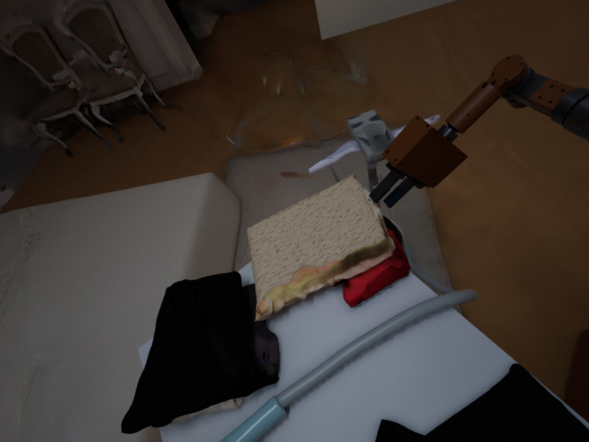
what depth is the black folded garment @ 194,357 at
Give it in inches. Round it. Digits only.
20
Say the depth of the beige knit sweater @ 344,249. Give it in inches. Round it. Digits only.
22
Estimate the distance from the camera to the red folded garment @ 361,285. Give it in inches. Round it. Digits only.
22
Find the distance between the long hose @ 298,391 and the camera. Give it in inches. Round it. Digits only.
19
